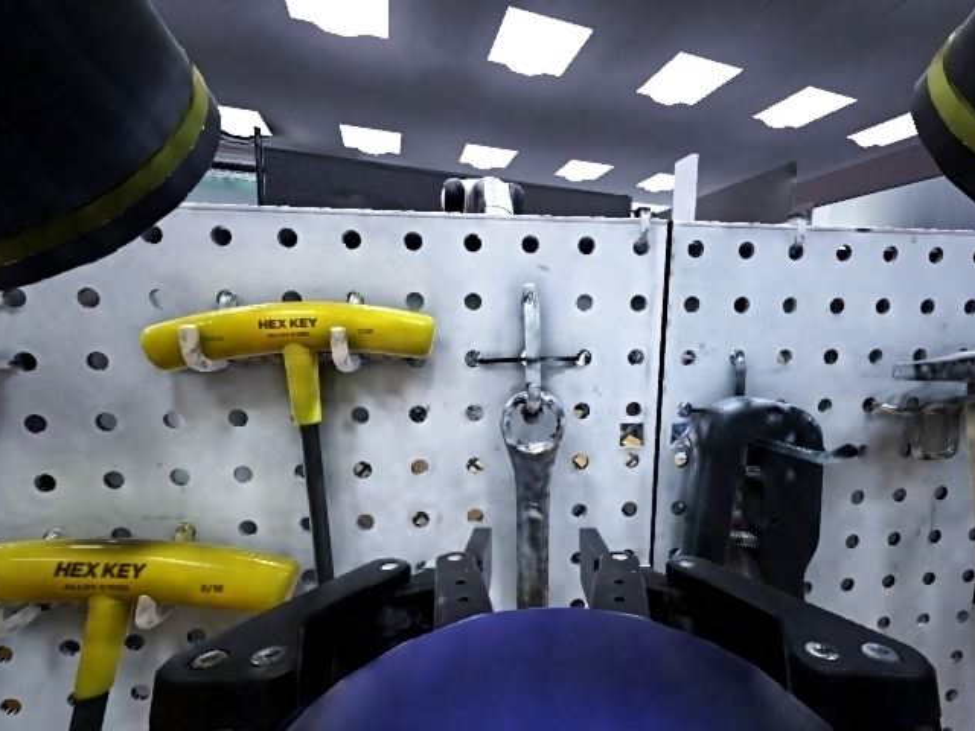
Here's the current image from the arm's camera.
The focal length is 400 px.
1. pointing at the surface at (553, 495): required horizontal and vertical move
Right: 0.4 inches, up: 0.7 inches
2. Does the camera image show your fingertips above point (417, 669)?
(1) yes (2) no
1
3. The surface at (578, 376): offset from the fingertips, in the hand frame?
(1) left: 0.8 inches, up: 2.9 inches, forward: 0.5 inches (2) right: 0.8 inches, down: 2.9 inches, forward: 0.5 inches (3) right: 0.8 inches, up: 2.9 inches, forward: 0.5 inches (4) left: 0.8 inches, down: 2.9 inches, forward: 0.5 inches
3
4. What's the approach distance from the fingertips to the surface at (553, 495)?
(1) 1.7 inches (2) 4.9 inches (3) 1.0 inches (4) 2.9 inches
3
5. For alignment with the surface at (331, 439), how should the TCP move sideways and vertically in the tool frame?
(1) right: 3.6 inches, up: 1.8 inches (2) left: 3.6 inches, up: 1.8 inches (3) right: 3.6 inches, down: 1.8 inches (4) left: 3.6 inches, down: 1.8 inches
2
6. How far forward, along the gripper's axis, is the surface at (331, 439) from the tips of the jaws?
0.3 inches
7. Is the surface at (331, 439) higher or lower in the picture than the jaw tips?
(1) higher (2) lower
1
